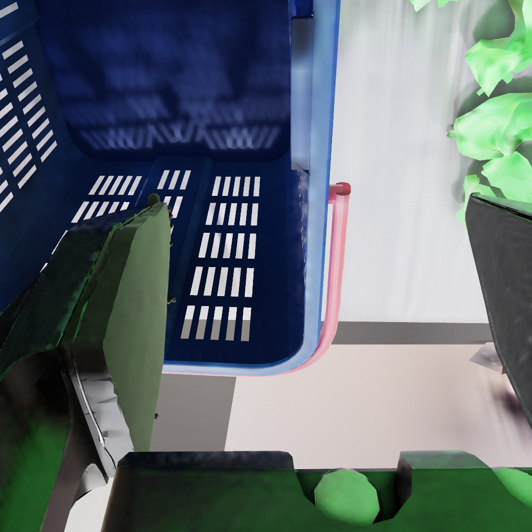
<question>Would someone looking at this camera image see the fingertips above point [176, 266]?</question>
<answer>yes</answer>
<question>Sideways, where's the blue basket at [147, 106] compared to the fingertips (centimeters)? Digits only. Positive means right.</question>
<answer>-8</answer>
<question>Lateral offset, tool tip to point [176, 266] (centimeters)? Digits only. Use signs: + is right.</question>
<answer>-5</answer>
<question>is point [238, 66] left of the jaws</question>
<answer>yes</answer>
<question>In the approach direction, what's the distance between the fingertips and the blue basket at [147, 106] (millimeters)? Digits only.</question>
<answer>193</answer>
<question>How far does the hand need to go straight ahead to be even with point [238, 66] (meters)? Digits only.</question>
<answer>0.19</answer>
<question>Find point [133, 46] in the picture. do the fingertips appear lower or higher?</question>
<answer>lower</answer>
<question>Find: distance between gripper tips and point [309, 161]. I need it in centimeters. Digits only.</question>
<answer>4</answer>
